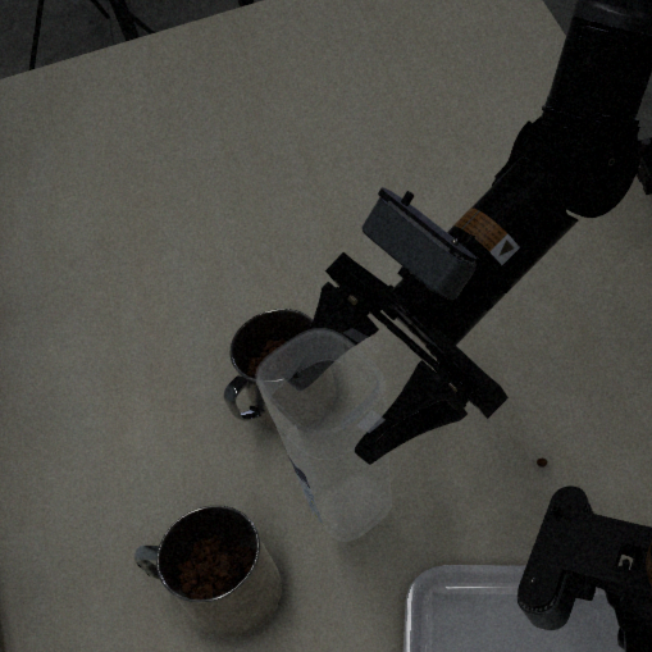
Q: depth of point 191,361 relative to the clear container at pixel 319,411, how much more
A: About 334 mm
Q: i need the depth for the steel mug at pixel 227,614
A: About 664 mm
Q: Which is at less depth: point 479,150 or point 584,178?
A: Point 584,178
Q: Is it point 55,254 or point 188,473 that's closer to the camera?
A: Point 188,473
